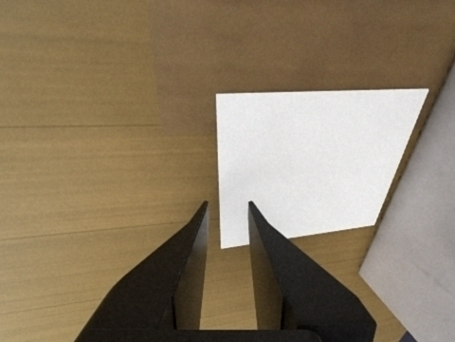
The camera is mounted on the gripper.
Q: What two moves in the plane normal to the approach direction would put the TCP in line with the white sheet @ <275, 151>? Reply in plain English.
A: For a straight-on approach to the white sheet, shift the end effector 3.0 centimeters right and 3.5 centimeters up.
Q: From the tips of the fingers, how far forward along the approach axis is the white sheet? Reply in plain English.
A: The gripper's remaining advance to be level with the white sheet is 1.1 centimeters.
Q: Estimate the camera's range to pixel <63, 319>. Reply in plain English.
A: The depth of pixel <63, 319> is 16.1 centimeters.
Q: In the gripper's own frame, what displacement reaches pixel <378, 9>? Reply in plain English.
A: The fingertips will meet pixel <378, 9> after a gripper-frame move of 8.0 centimeters right, 11.2 centimeters up and 0.8 centimeters forward.
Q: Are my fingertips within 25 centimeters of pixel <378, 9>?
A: Yep.
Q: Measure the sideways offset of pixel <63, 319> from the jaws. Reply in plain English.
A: I need to move sideways to line up with pixel <63, 319>, and the move is 13.3 centimeters left.
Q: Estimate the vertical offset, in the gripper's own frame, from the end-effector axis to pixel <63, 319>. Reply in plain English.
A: The up/down offset of pixel <63, 319> from the tool axis, in the gripper frame, is 10.1 centimeters down.
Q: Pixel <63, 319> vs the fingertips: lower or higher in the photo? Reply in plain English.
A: In the photo, pixel <63, 319> appears lower than the fingertips.
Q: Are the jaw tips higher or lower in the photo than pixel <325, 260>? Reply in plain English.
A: The jaw tips are higher in the photo.
